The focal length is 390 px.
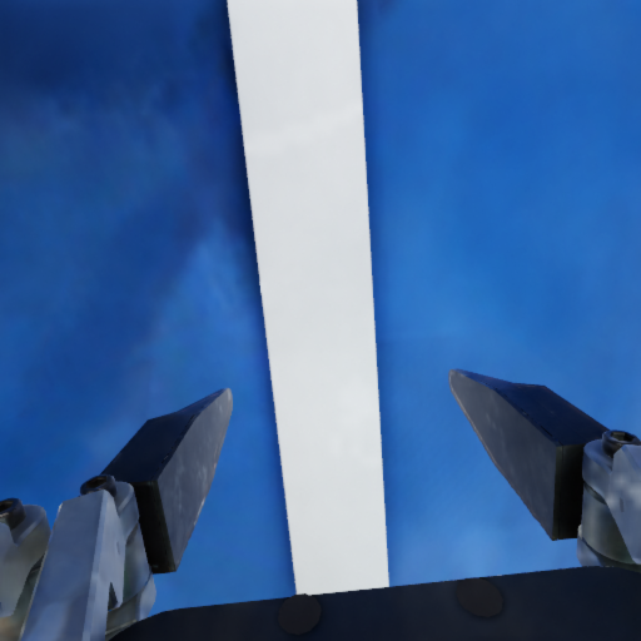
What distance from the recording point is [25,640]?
3.5cm

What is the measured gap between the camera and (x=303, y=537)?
0.619 feet

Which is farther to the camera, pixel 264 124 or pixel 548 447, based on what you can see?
pixel 264 124

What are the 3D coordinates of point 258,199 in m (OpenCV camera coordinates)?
(-0.024, -0.047, 0.155)

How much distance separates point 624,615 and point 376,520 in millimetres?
162

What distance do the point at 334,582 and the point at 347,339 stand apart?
0.408ft

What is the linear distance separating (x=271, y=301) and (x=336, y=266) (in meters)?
0.031

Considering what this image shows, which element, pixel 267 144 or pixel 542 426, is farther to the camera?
pixel 267 144

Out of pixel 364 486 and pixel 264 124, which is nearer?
pixel 264 124

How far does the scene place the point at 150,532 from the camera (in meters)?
0.074

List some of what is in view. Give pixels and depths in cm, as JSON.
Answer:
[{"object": "white metal strip", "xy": [326, 321], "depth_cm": 16.6}]

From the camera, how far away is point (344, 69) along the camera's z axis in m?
0.145

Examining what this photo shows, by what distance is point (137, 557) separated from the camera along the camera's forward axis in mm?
66

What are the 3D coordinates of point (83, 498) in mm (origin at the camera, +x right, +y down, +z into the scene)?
(-33, 25, 55)

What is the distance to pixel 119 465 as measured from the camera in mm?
78

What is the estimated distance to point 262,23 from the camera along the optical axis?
5.58 inches

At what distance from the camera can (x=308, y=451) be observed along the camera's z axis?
0.179 metres

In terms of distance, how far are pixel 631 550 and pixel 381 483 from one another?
0.456ft
